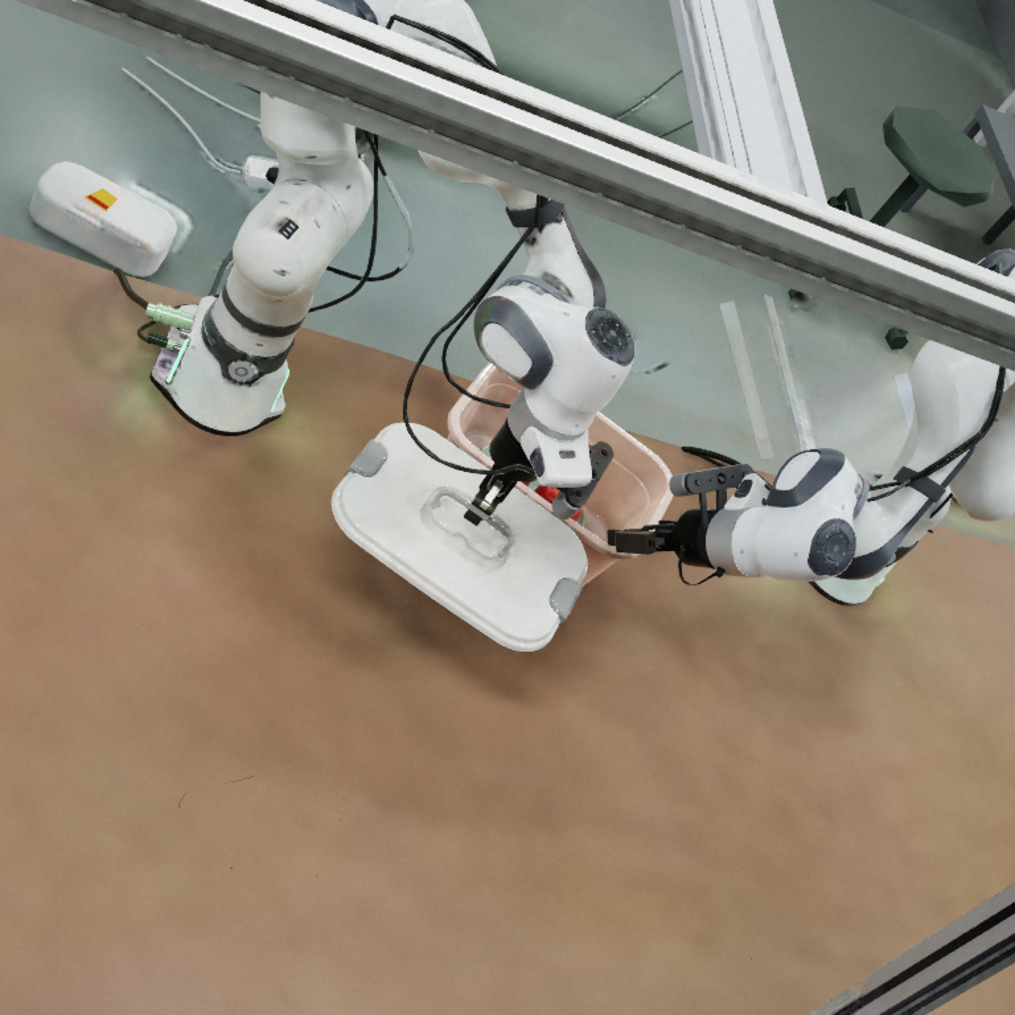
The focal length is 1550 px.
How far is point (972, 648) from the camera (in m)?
2.594
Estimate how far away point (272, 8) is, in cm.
60.1
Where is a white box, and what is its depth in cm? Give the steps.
Location: (114, 220)
Edges: (37, 184), (167, 252)
Span in the image = sqrt((167 - 37)^2 + (252 - 184)^2) = 147 px
Physical span: about 28.8 cm
Distance = focal length * physical span / span in the image = 1550 * 28.8 / 147 = 303.7 cm
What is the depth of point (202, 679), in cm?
186.2
